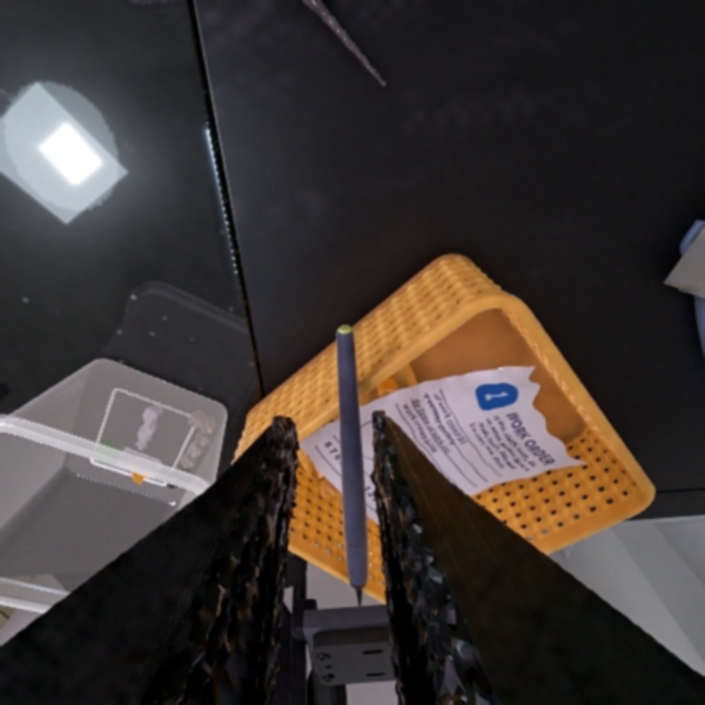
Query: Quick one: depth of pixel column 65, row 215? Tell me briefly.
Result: That's 0.132 m.
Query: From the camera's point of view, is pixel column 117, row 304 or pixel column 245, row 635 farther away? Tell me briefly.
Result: Pixel column 117, row 304.
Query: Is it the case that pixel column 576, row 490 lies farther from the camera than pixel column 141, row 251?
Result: yep
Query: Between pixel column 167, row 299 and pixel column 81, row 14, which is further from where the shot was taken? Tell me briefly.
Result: The more distant is pixel column 167, row 299.
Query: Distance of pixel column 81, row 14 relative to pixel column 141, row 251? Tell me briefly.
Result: My estimate is 0.067 m.
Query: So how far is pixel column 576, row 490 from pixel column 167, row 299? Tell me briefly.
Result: I get 0.201 m.
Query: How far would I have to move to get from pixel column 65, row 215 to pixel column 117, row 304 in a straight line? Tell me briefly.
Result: Best guess: 0.035 m.
